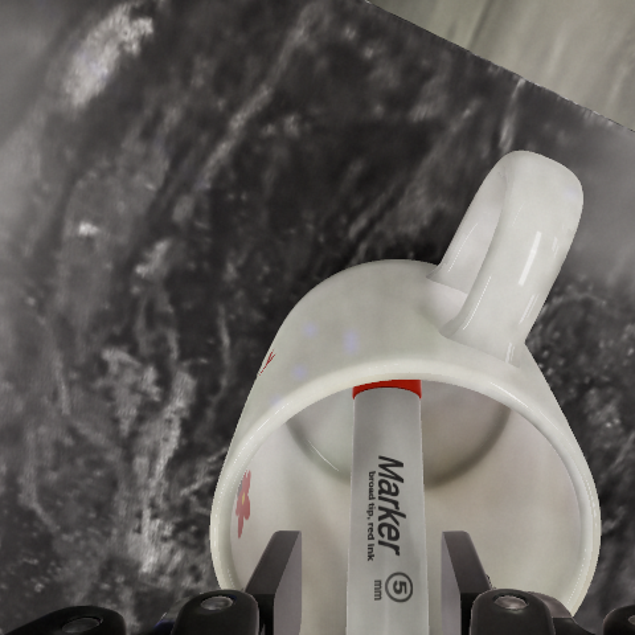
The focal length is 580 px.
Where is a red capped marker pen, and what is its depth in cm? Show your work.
Pixel: (392, 430)
Opposite edges: (350, 511), (424, 511)
Size in pixels = 424 - 350 = 74 px
Real size ~ 2.0 cm
Depth = focal length * real size / size in pixels = 580 * 2.0 / 74 = 15.7 cm
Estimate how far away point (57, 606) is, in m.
0.26
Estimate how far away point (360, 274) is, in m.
0.19
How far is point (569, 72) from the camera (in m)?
1.11
